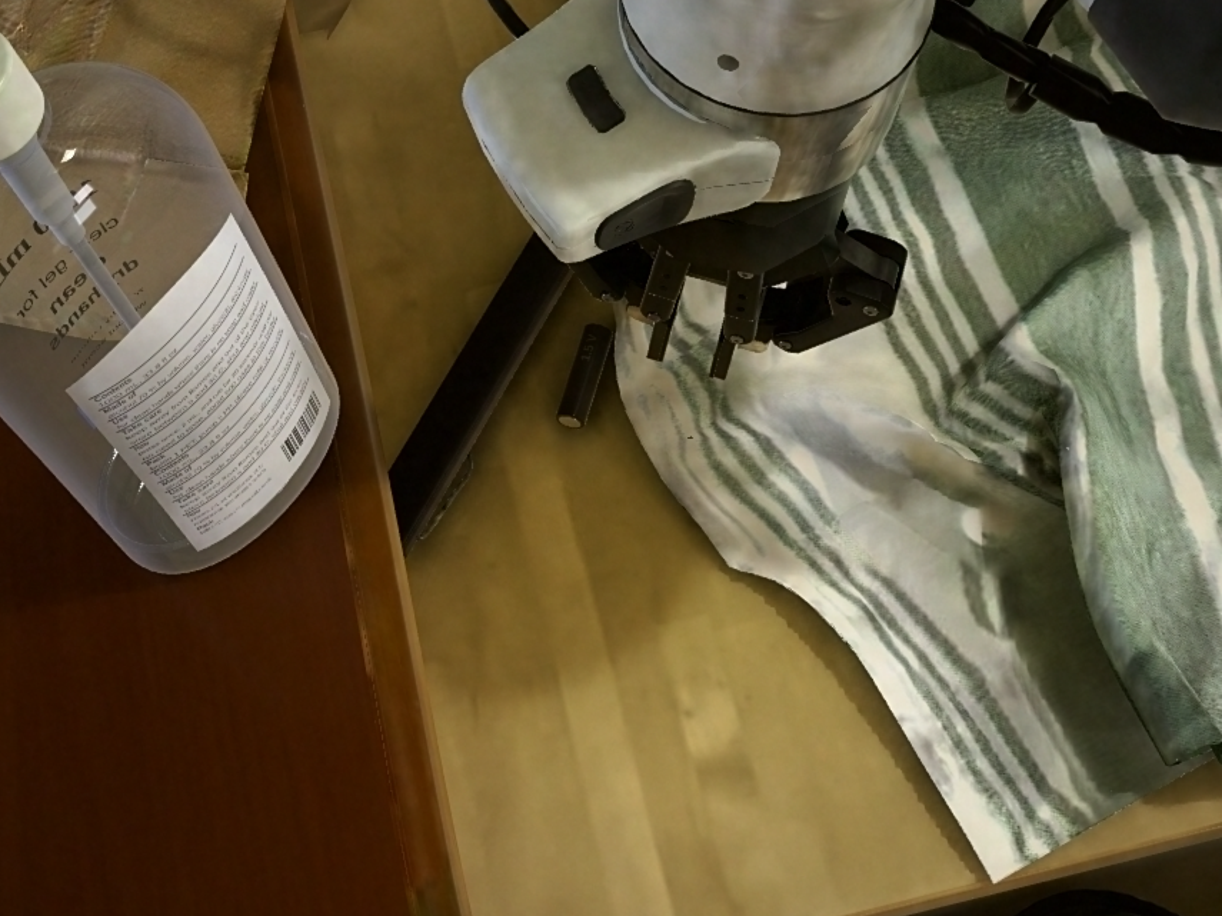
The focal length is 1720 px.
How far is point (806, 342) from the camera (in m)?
0.637
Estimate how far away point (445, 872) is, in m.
0.565
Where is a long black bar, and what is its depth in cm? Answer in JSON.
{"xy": [443, 440], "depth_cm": 78.0}
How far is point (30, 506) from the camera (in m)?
0.643
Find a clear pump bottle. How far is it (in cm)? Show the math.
Pixel: (125, 246)
Edges: (1, 417), (252, 218)
Size in the image = √((252 − 1)² + (417 − 218)²) = 320 px
Actual size ≈ 9.5 cm
Depth = focal length × actual size ÷ size in the image = 1720 × 9.5 ÷ 320 = 51.1 cm
